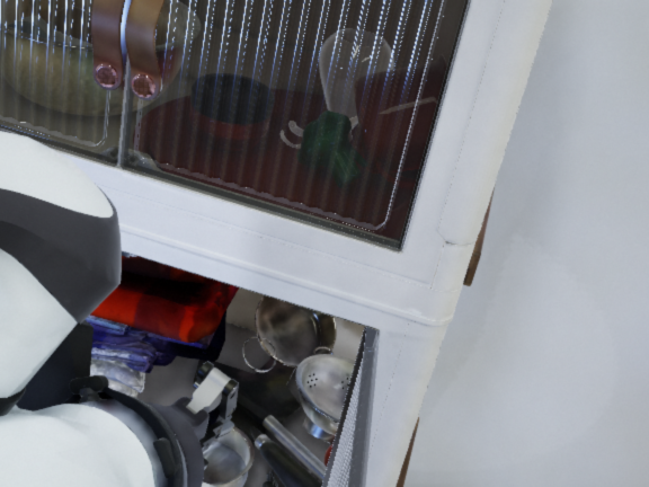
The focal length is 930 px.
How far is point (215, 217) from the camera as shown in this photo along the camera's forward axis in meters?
0.613

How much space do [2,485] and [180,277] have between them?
465mm

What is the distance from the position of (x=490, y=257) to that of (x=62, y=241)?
2.413 ft

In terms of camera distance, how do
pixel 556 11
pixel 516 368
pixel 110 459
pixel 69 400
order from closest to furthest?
1. pixel 110 459
2. pixel 69 400
3. pixel 556 11
4. pixel 516 368

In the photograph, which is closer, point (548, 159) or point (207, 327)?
point (207, 327)

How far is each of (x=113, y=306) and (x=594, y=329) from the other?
1.801 feet

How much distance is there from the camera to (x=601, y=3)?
2.941 ft

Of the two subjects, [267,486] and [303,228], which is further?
[267,486]

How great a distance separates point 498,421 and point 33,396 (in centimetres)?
74.3

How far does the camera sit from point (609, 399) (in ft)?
3.513

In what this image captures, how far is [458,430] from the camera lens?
3.809 feet

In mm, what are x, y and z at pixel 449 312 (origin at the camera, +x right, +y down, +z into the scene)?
(82, 45, 610)

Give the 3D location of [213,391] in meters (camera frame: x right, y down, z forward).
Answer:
(-0.069, 0.092, 0.573)

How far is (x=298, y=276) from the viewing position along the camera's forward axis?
61.8 cm

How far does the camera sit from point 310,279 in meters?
0.617

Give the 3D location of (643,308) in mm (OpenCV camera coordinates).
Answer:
(345, 70, 1010)

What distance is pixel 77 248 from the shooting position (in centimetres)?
38.0

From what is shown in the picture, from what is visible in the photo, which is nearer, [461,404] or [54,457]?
[54,457]

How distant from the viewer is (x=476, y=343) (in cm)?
110.0

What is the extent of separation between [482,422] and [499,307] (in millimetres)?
164

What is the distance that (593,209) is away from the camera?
98.3 centimetres

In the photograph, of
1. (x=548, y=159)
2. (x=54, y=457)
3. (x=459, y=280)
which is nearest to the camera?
(x=54, y=457)

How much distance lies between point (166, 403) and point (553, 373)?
0.464 metres
